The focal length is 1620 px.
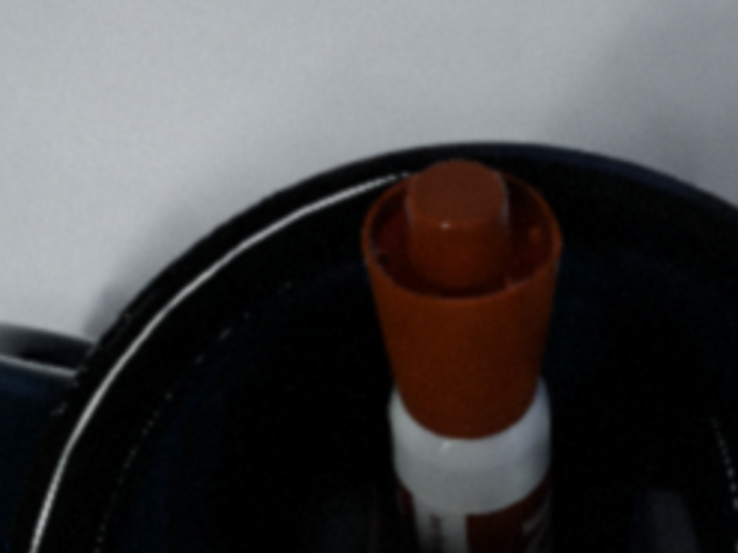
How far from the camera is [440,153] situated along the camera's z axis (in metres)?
0.17

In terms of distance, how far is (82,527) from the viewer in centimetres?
16.8

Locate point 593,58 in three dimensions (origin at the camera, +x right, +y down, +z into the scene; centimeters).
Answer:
(3.6, -3.5, 25.8)

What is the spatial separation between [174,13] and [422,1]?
0.04 metres

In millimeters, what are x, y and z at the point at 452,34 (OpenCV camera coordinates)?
(14, -39, 260)

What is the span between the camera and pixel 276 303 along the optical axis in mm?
168

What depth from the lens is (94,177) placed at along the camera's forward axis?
26.4 centimetres

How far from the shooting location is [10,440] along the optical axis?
0.18 metres

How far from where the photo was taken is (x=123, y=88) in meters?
0.26

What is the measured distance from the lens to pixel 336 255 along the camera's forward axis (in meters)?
0.17

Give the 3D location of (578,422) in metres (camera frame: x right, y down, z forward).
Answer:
(0.032, 0.022, 0.242)

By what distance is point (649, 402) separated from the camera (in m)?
0.24

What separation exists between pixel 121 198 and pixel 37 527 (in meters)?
0.10

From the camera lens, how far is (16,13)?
265 mm
